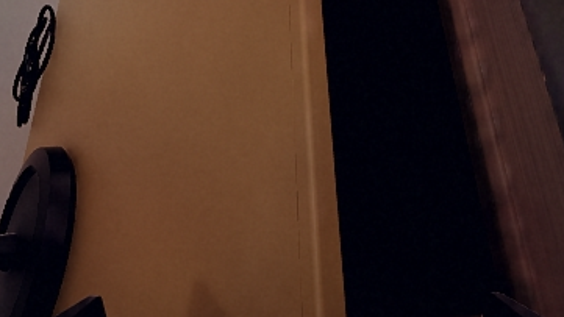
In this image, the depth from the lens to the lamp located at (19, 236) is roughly 294 mm.
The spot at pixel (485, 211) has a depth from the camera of 147 mm.
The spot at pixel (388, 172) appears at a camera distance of 270 mm.
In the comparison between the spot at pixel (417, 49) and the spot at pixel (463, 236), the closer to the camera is the spot at pixel (463, 236).
